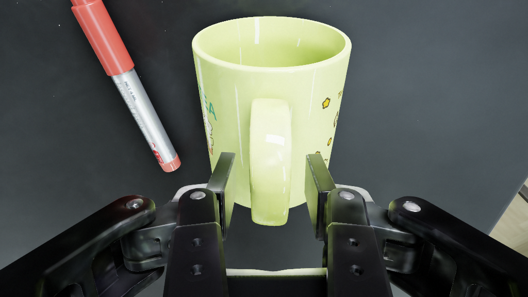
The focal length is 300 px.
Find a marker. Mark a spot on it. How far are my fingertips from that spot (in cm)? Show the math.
Where the fingertips would meet: pixel (270, 173), depth ≈ 14.4 cm
Marker: pixel (147, 127), depth ≈ 22.8 cm
Forward = object depth − fingertip depth = 22.8 − 14.4 = 8.4 cm
Right of the fingertips ≈ -9.1 cm
Down from the fingertips ≈ -2.8 cm
Total distance = √(forward² + right² + down²) = √(8.4² + (-9.1)² + (-2.8)²) = 12.7 cm
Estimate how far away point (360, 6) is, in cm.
19.6
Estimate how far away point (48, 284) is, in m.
0.07
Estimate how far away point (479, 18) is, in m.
0.20
